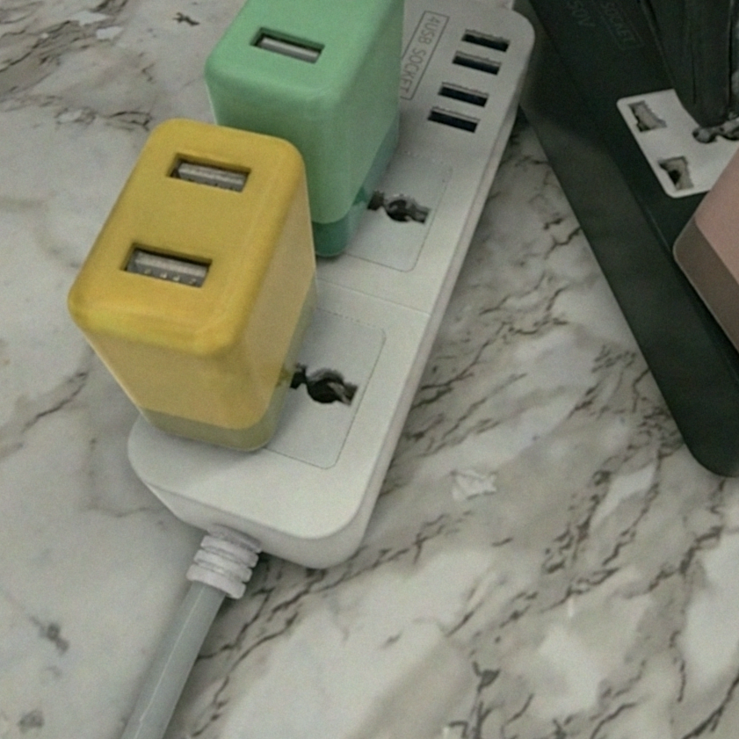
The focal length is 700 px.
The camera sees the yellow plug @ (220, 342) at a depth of 0.100 meters.
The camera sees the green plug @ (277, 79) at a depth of 0.121 meters.
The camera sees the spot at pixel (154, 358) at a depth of 0.106 meters.
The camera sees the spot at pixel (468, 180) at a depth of 0.171 meters.
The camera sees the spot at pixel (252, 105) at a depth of 0.124 meters.
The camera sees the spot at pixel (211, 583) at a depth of 0.143 meters.
